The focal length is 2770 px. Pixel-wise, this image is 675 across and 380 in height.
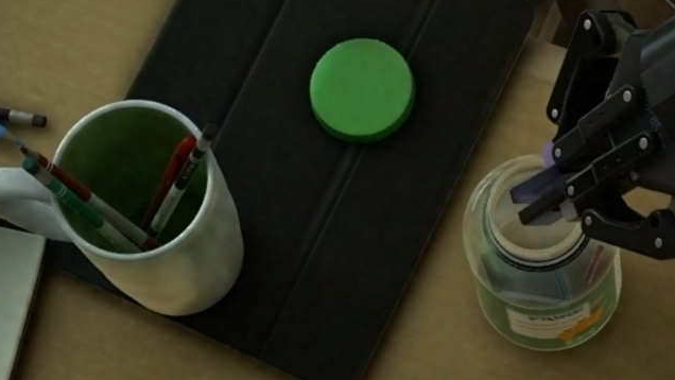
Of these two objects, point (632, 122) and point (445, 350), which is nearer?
point (632, 122)

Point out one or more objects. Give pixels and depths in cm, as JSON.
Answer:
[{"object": "marker", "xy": [176, 194], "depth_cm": 144.2}, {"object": "purple white pencil", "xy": [7, 116], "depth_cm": 159.0}]

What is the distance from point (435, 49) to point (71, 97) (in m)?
0.212

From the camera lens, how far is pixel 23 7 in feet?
5.297

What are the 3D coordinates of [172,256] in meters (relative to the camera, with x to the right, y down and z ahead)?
(-0.084, 0.034, 1.403)

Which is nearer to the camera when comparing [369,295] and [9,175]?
[9,175]

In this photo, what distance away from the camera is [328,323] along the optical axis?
152.8 centimetres

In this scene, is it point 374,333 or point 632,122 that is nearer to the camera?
point 632,122

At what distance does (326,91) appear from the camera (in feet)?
5.098

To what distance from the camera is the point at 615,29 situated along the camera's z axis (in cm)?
130.7

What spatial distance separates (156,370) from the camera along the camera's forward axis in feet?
5.068

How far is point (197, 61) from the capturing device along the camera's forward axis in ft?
5.182

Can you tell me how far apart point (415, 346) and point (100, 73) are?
9.66 inches

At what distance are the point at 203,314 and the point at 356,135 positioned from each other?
131mm

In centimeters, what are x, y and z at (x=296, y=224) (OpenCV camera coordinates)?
(-2.3, 1.9, 154.6)

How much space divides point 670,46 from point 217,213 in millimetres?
288

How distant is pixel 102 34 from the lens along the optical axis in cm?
160.4

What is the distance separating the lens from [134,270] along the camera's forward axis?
1.411 metres
